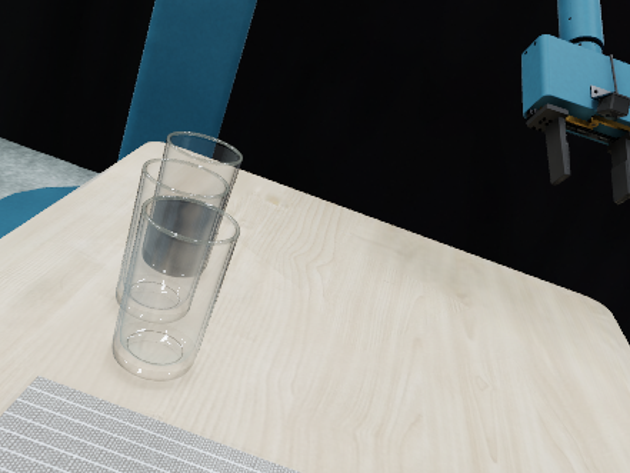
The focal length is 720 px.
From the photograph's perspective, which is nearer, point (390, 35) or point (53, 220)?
point (53, 220)

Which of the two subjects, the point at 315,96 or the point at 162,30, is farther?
the point at 315,96

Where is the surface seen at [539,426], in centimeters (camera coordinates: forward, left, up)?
(58.2, -18.3, -15.5)

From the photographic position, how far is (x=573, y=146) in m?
1.527

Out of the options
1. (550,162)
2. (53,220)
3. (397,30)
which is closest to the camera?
(53,220)

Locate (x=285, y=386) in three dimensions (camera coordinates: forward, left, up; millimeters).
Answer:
(519, 22, -108)

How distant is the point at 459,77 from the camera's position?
1.519 m

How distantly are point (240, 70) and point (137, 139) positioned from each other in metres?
0.507

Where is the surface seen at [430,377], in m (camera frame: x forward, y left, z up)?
(0.596, -0.096, -0.118)

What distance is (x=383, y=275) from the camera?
75.3 centimetres

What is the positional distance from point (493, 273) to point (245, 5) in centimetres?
54.2

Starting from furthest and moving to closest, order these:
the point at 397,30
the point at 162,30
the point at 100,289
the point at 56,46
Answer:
the point at 56,46
the point at 397,30
the point at 162,30
the point at 100,289

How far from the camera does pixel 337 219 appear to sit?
2.808 feet

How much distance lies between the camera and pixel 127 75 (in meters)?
1.613

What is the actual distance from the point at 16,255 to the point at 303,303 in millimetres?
240

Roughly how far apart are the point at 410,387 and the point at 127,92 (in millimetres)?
1246

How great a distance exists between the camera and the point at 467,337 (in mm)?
685

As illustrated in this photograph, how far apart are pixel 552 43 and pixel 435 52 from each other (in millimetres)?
744

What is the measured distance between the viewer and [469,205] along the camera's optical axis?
5.275 ft

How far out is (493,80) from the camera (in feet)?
4.954

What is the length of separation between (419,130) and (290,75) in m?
0.305

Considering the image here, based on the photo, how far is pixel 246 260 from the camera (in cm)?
68.0

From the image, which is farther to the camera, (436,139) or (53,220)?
(436,139)
